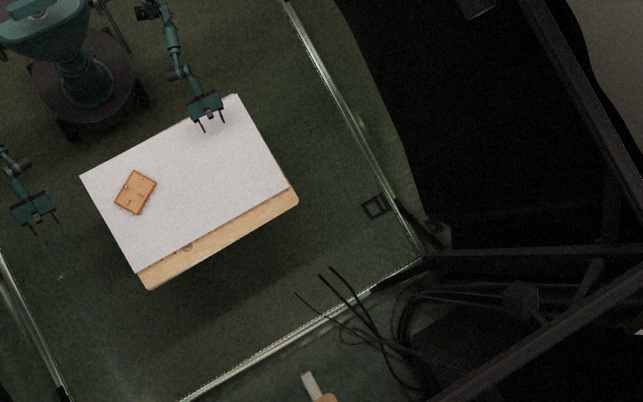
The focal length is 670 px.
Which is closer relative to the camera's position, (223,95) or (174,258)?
(174,258)

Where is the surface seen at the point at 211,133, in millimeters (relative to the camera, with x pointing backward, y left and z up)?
(-3086, 507, 310)

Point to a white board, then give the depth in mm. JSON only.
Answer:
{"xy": [216, 186], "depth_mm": 3069}

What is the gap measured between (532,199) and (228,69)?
1966 mm

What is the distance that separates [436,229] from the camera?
3.844 metres

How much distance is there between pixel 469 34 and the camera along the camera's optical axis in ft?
7.615

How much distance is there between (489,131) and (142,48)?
6.744ft

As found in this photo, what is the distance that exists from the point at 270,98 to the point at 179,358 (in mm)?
1501

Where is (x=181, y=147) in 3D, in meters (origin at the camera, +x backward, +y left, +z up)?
(-3.057, 0.640, 0.243)

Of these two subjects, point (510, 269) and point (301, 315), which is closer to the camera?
point (510, 269)

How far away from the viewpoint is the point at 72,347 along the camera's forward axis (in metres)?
3.468

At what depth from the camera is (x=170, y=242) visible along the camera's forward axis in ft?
9.887

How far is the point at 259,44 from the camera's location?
12.357 feet

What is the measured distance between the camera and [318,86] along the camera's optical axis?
149.73 inches

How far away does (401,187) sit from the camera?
150.97 inches

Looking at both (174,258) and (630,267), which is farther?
(174,258)

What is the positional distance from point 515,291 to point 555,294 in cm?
57.3

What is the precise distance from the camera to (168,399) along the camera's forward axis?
352.5cm
